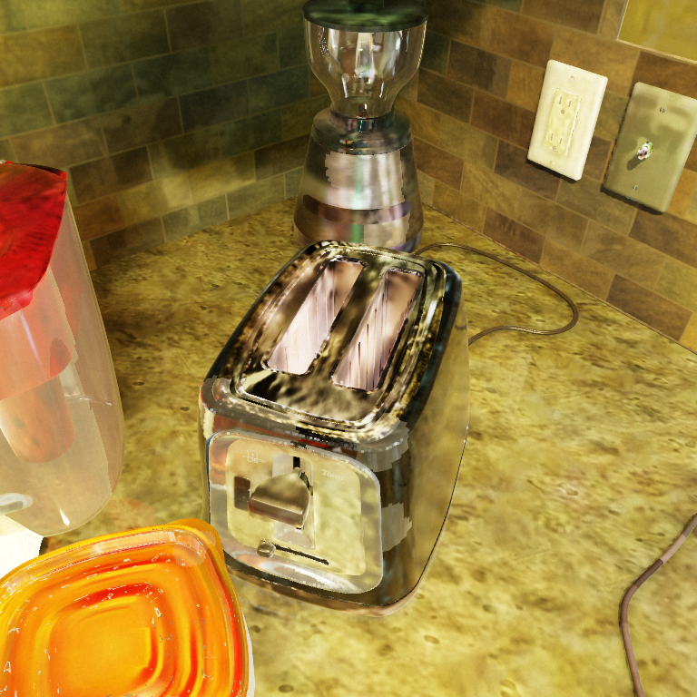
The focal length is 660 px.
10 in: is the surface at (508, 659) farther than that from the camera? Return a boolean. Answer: True
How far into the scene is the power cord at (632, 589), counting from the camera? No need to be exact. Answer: Around 20 in.
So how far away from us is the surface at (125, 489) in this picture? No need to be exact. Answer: The camera is 23 in from the surface at (125, 489).
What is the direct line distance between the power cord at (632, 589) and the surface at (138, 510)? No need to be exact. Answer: Looks like 16 in.
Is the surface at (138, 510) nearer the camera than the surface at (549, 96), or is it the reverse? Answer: The surface at (138, 510) is the nearer one.
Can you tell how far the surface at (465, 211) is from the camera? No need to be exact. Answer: 37 in or so.
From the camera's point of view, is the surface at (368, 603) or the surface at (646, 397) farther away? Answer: My answer is the surface at (646, 397).
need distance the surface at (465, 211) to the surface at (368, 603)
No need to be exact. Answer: 24 in or so.
